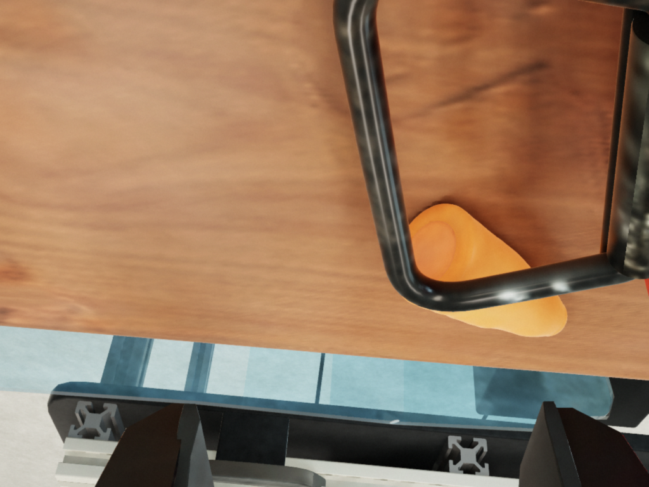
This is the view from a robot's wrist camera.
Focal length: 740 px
nearest pick (pixel (353, 21), pixel (359, 292)): Pixel (353, 21).
nearest pick (pixel (480, 200), pixel (213, 71)): Pixel (213, 71).
dist pixel (213, 71) to pixel (353, 21): 6.8 cm.
camera range to pixel (2, 108): 19.9 cm.
pixel (444, 96) z-depth: 18.6 cm.
